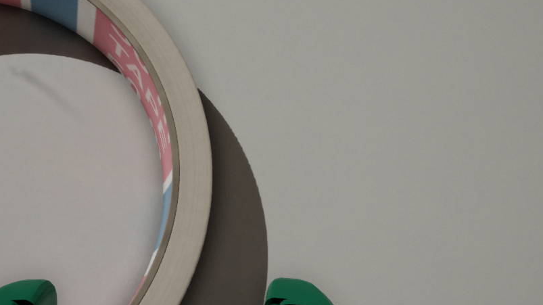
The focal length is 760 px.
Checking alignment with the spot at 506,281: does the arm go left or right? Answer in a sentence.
The answer is right.
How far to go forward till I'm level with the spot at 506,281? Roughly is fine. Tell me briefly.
0.04 meters more.
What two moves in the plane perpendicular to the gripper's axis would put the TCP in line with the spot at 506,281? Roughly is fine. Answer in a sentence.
Shift 0.07 meters to the right and 0.03 meters down.
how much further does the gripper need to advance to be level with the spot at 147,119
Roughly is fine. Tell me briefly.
The spot at 147,119: 0.05 meters.
